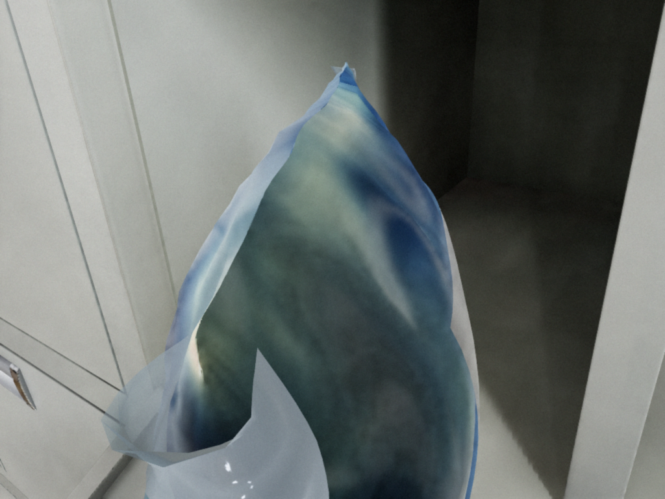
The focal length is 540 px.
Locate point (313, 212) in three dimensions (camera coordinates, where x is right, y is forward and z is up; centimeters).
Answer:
(-0.1, 3.1, 0.2)

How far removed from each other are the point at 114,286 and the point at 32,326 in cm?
13.3

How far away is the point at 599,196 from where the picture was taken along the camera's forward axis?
1.684 ft

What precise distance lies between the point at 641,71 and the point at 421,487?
518mm

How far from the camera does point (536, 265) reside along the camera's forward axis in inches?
16.21

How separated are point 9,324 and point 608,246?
45.5 centimetres

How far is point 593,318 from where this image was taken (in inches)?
13.76

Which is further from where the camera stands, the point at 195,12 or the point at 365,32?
the point at 365,32

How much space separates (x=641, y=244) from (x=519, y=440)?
0.138 m

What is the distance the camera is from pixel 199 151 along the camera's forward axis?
10.57 inches

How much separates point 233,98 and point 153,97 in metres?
0.050

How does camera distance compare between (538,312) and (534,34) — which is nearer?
(538,312)

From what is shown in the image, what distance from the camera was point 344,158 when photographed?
39 millimetres

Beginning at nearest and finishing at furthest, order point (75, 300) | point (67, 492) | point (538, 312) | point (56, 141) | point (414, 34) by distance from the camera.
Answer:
point (56, 141) < point (75, 300) < point (538, 312) < point (414, 34) < point (67, 492)

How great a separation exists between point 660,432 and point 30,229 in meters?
0.339

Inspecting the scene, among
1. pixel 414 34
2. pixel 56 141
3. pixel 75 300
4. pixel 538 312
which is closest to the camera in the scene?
pixel 56 141

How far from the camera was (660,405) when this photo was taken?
281mm

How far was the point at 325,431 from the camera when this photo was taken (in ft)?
0.086

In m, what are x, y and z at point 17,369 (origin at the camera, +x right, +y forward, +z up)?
(-0.237, 0.406, -0.090)

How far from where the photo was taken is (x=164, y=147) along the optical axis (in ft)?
0.822

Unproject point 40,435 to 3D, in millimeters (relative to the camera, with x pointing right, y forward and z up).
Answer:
(-245, 452, -156)

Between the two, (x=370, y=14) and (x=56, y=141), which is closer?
(x=56, y=141)

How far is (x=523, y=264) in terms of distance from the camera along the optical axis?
414mm
